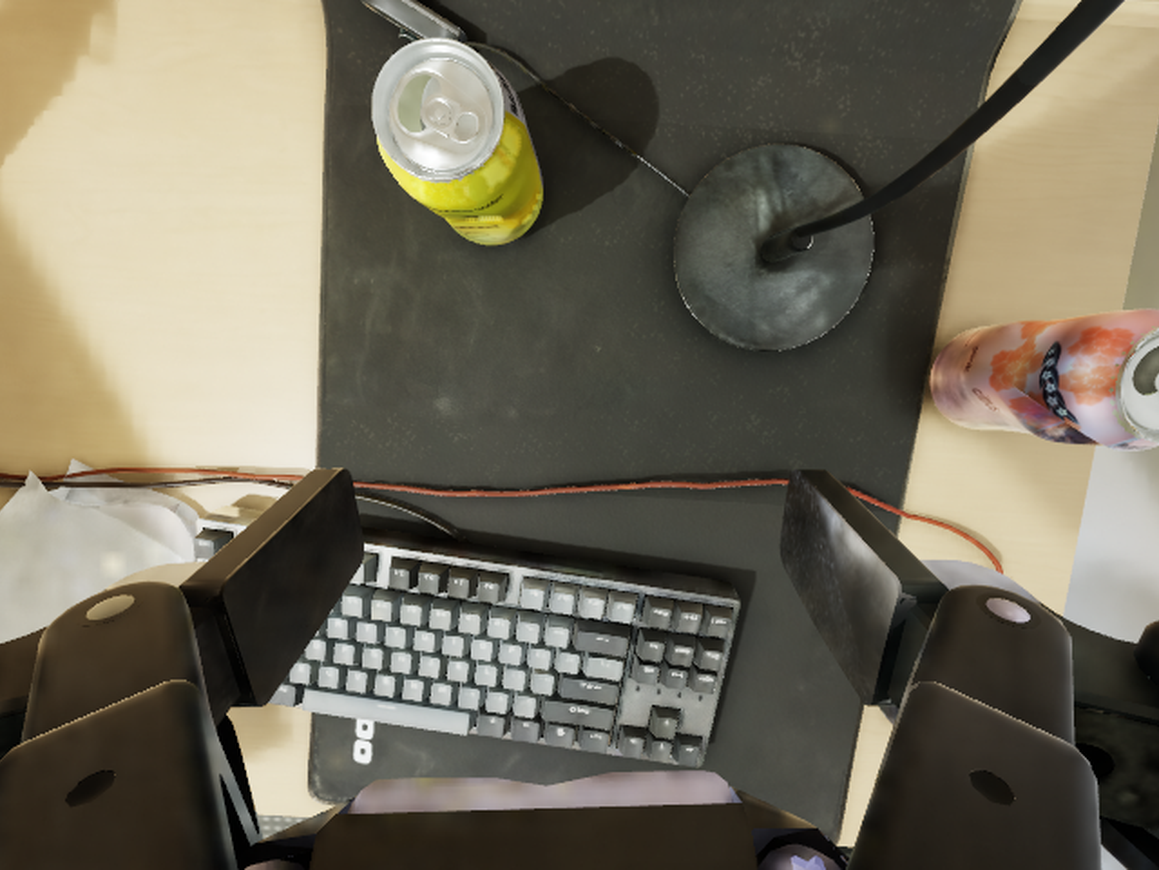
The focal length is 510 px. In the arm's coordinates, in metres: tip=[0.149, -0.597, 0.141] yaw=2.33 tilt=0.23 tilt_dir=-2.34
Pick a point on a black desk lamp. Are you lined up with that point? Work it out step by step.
Black desk lamp: pixel (743, 267)
Going straight down, the gripper lands at: (587, 404)
Error right in the image: about 0.095 m
Error up in the image: about 0.085 m
Image right, in the arm's axes = (cos(yaw), sin(yaw)) = (cos(2.33), sin(2.33)) = (-0.688, 0.725)
Image up, in the arm's axes = (-sin(yaw), cos(yaw)) = (-0.725, -0.688)
Move = error right * image right + error up * image up = 0.095 * (-0.688, 0.725) + 0.085 * (-0.725, -0.688) = (-0.127, 0.010) m
Target = tip + move = (0.149, -0.597) + (-0.127, 0.010) = (0.022, -0.587) m
Distance to move = sqrt((-0.127)^2 + 0.010^2) = 0.127 m
Lined up (within 0.02 m)? 0.127 >= 0.02, so no
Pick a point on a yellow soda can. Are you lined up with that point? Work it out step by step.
Yellow soda can: pixel (440, 136)
Going straight down, the gripper lands at: (587, 404)
Error right in the image: about -0.058 m
Error up in the image: about 0.119 m
Image right, in the arm's axes = (cos(yaw), sin(yaw)) = (cos(2.33), sin(2.33)) = (-0.688, 0.725)
Image up, in the arm's axes = (-sin(yaw), cos(yaw)) = (-0.725, -0.688)
Move = error right * image right + error up * image up = -0.058 * (-0.688, 0.725) + 0.119 * (-0.725, -0.688) = (-0.046, -0.124) m
Target = tip + move = (0.149, -0.597) + (-0.046, -0.124) = (0.103, -0.721) m
Distance to move = sqrt((-0.046)^2 + (-0.124)^2) = 0.132 m
Lined up (within 0.02 m)? 0.132 >= 0.02, so no
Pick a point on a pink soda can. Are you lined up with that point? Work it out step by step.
Pink soda can: pixel (1111, 361)
Going straight down, the gripper lands at: (587, 404)
Error right in the image: about 0.233 m
Error up in the image: about 0.028 m
Image right, in the arm's axes = (cos(yaw), sin(yaw)) = (cos(2.33), sin(2.33)) = (-0.688, 0.725)
Image up, in the arm's axes = (-sin(yaw), cos(yaw)) = (-0.725, -0.688)
Move = error right * image right + error up * image up = 0.233 * (-0.688, 0.725) + 0.028 * (-0.725, -0.688) = (-0.181, 0.150) m
Target = tip + move = (0.149, -0.597) + (-0.181, 0.150) = (-0.032, -0.447) m
Distance to move = sqrt((-0.181)^2 + 0.150^2) = 0.235 m
Lined up (within 0.02 m)? 0.235 >= 0.02, so no
